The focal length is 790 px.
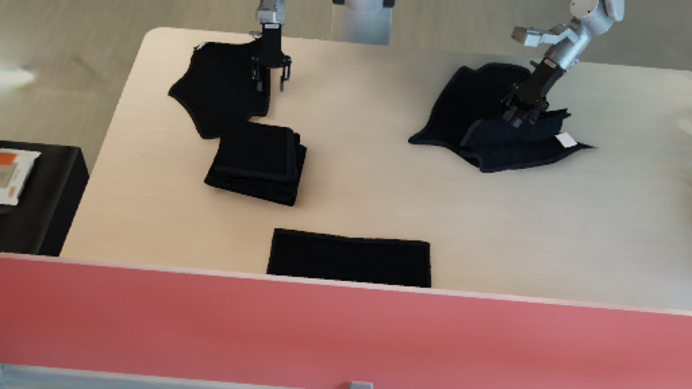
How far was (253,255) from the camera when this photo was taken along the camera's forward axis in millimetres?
1522

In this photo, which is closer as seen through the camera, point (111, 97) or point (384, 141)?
point (384, 141)

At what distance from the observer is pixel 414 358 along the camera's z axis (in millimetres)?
1165

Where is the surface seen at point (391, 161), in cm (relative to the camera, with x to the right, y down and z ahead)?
(9.7, -7.1, 170.0)

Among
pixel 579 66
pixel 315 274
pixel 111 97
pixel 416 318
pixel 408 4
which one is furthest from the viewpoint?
pixel 408 4

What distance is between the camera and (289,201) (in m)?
1.59

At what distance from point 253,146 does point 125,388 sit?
21.89 inches

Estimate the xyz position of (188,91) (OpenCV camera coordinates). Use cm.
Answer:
(-35.6, -23.4, 179.4)

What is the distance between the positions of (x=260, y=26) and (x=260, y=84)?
1.44 m

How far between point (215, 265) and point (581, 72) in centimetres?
101.7

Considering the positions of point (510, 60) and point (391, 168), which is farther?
point (510, 60)

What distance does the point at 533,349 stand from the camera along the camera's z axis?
3.680 ft

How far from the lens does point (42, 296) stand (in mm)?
1102

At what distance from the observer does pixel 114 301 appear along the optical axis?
3.609ft

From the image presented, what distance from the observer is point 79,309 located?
1123mm

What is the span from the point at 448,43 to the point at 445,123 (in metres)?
1.44

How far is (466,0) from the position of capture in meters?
3.33
